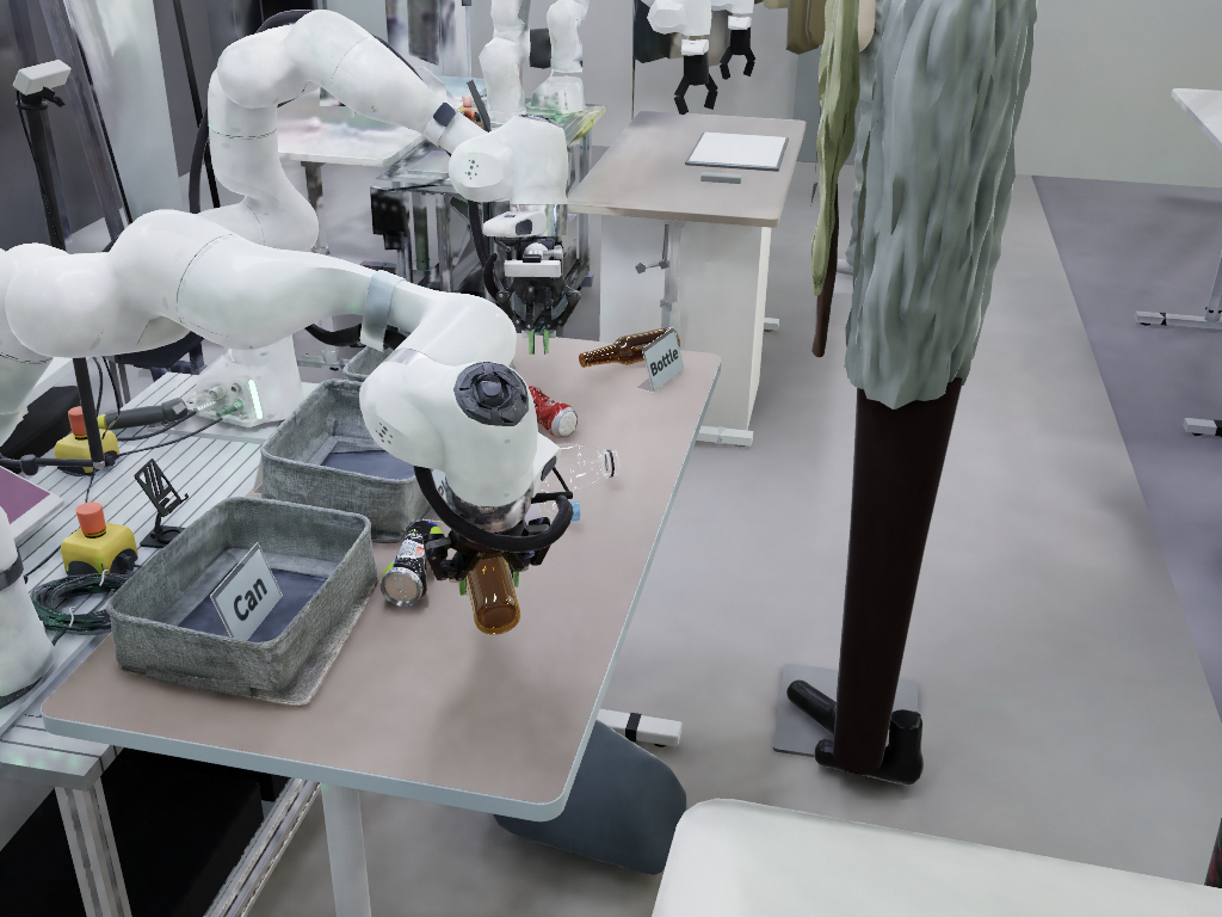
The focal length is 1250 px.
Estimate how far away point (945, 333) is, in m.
2.01
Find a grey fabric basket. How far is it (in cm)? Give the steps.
Pixel: (319, 622)
Opposite edges: (132, 575), (360, 616)
Size in pixels = sqrt((360 - 132)^2 + (616 - 575)^2) = 232 px
Physical size: about 27.0 cm
Depth = focal length * physical size / size in pixels = 1250 * 27.0 / 232 = 145.5 cm
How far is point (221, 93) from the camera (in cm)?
202.0
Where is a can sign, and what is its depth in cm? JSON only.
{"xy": [242, 616], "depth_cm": 150.3}
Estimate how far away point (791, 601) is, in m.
3.13
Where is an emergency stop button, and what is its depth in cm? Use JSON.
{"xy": [85, 548], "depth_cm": 184.8}
